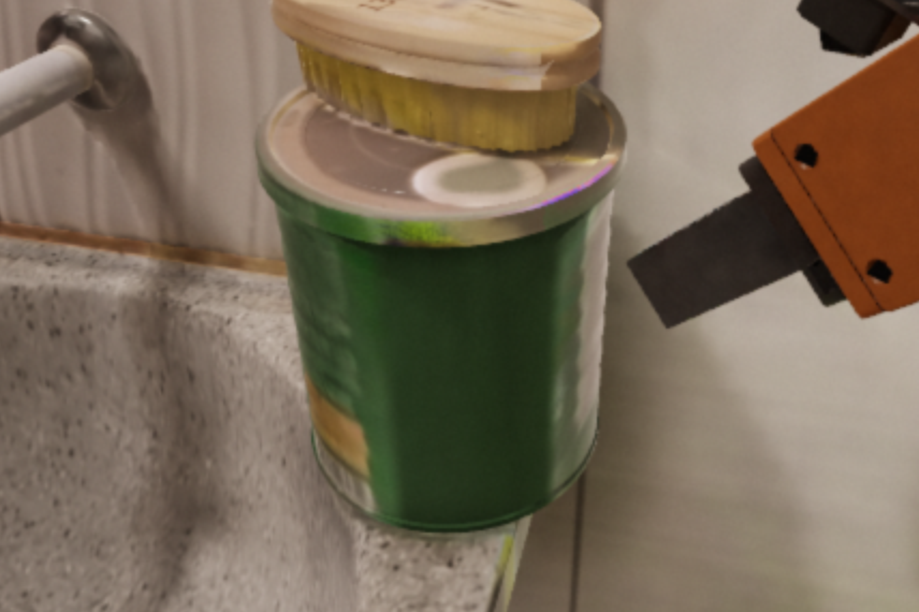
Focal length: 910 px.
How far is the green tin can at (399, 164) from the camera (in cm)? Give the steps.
Actual size ≈ 12.2 cm
Edges: (257, 166), (624, 163)
Size in pixels = √((624 − 257)² + (166 − 163)²) = 367 px
Depth = focal length × actual size / size in pixels = 910 × 12.2 / 367 = 30.3 cm
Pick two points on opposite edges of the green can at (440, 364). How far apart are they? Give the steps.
Actual size ≈ 11.4 cm
Edges: (302, 371), (601, 358)
Size in pixels = √((601 − 302)² + (371 − 358)²) = 299 px
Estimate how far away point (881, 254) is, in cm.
17.6
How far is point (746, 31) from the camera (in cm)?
37.9
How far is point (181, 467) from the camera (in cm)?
50.2
